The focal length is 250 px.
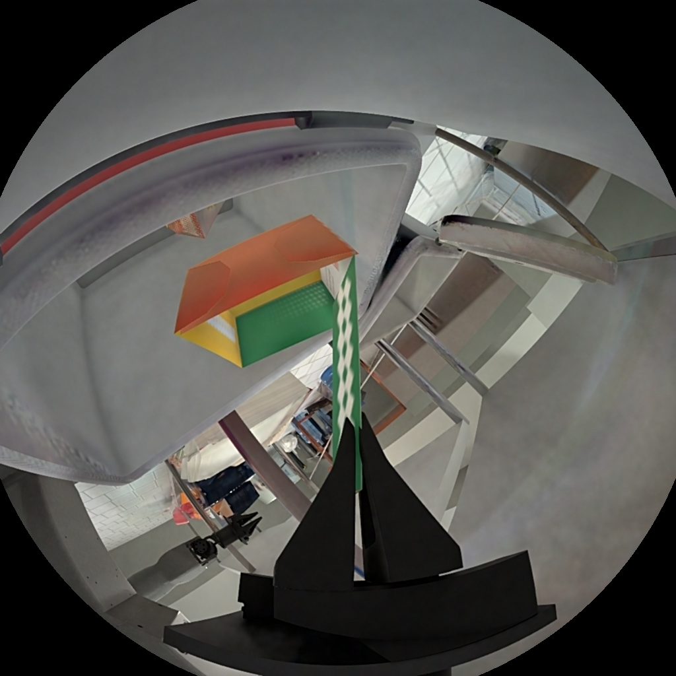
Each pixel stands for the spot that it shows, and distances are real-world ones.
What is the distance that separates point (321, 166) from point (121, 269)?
36.5 centimetres

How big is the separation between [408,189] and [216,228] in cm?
31.3

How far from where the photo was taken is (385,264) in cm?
31.9

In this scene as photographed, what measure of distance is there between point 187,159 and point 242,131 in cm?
3.4

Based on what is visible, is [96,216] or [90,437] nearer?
[96,216]

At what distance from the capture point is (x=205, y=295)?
0.12m

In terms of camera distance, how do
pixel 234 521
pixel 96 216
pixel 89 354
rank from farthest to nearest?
pixel 234 521 > pixel 89 354 > pixel 96 216

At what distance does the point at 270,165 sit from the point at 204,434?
568 millimetres

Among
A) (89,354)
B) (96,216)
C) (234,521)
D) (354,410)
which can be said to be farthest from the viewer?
(234,521)

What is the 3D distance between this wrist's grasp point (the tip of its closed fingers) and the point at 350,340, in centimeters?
3.9

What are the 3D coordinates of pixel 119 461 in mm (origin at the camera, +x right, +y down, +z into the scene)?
(-219, 123, 163)

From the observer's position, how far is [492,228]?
229 mm

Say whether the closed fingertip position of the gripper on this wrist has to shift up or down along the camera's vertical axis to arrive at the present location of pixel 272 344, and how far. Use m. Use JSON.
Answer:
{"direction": "up", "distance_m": 0.034}

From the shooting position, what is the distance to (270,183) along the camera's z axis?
3.60 inches

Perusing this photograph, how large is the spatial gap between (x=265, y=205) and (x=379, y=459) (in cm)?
34.6

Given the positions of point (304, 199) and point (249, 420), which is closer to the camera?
point (304, 199)

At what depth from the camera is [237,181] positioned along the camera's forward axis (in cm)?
8.0

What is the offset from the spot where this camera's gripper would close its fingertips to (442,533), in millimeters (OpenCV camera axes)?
(19, 11, -68)

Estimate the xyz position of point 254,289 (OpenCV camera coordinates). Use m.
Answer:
(-0.043, -0.025, 0.123)

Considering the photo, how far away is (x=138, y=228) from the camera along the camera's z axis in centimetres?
6.2

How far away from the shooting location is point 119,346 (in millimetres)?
223

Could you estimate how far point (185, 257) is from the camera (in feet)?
1.00

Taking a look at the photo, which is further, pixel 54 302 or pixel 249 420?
pixel 249 420

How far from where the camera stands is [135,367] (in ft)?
0.71

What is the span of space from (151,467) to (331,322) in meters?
0.23

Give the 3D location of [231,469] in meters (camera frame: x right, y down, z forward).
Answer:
(-0.645, 0.797, 1.290)

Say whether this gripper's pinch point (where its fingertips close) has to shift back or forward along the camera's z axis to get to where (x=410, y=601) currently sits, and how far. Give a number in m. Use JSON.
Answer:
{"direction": "back", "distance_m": 0.082}
